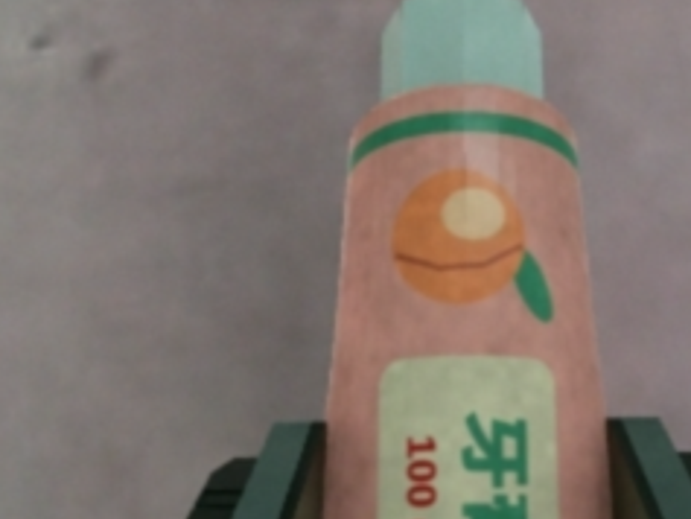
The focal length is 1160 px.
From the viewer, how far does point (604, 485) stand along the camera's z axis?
0.477 feet

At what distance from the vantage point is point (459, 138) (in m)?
0.16

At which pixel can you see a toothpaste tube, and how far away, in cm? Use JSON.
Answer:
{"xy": [462, 190], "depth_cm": 15.3}

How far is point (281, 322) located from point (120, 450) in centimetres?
5.7

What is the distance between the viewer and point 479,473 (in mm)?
142

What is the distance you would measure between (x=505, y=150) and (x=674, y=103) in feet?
0.69

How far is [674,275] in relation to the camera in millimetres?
328

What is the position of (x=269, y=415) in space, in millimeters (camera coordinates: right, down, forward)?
(-21, 44, 324)

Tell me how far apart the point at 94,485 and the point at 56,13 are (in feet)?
0.50

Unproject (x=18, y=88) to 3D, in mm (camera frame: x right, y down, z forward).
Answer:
(-100, -52, 370)

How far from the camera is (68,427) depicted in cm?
32.9

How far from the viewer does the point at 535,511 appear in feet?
0.46

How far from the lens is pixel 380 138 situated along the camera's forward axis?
0.16m

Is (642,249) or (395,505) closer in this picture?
(395,505)

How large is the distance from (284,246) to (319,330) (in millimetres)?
28

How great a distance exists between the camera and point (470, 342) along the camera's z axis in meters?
0.15
